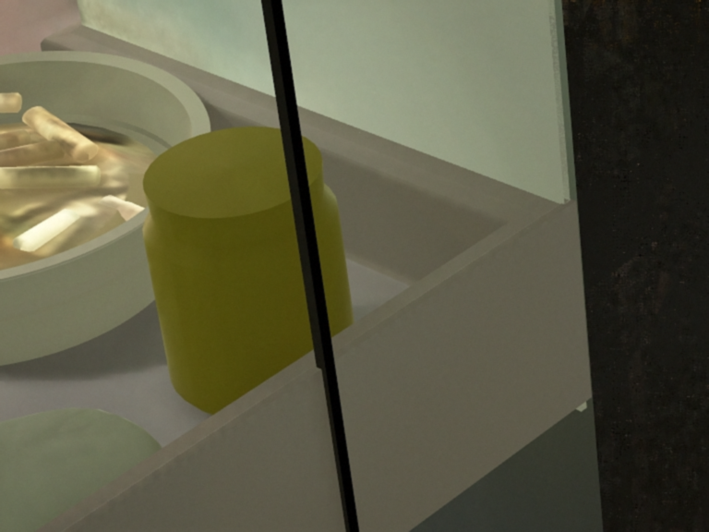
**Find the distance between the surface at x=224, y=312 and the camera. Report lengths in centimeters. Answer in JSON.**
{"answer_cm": 78.5}

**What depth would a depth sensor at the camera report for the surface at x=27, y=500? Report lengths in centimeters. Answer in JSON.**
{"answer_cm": 75.0}

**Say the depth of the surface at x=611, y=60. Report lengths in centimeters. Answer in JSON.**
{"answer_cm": 113.5}

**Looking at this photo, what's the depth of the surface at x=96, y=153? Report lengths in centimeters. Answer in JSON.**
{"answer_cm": 91.9}

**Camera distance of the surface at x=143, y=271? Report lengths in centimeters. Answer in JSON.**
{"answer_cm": 86.6}

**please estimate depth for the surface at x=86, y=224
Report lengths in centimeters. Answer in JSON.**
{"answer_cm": 87.9}

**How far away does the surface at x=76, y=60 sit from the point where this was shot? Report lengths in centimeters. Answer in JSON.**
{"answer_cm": 95.3}

